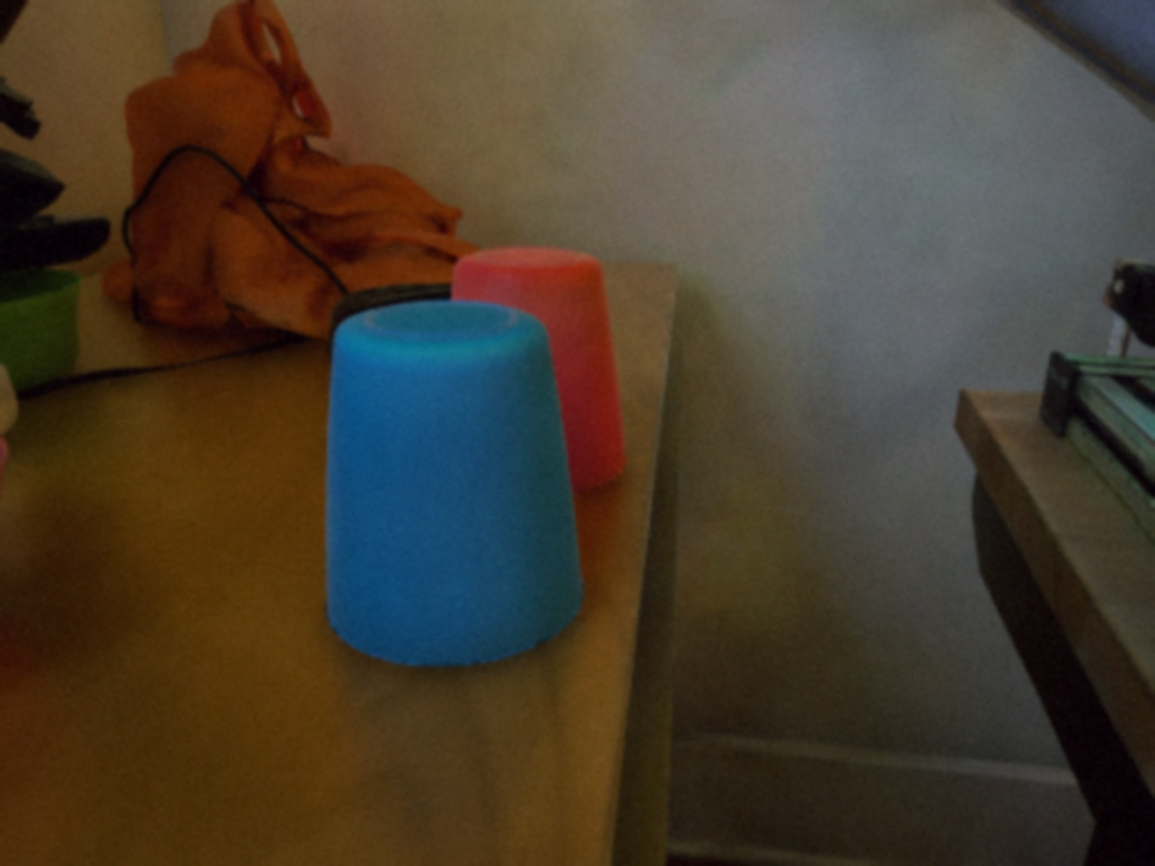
Prompt: Across, is the blue cup located at <431, 467> bigger than 2.7 cm? Reply YES or NO.
Response: YES.

Prompt: Quick question, how long is the blue cup located at <431, 467>? Give it in centimetres.
Response: 9.9

Prompt: what depth is the blue cup located at <431, 467> at
Give it in centimetres.
Response: 21.0

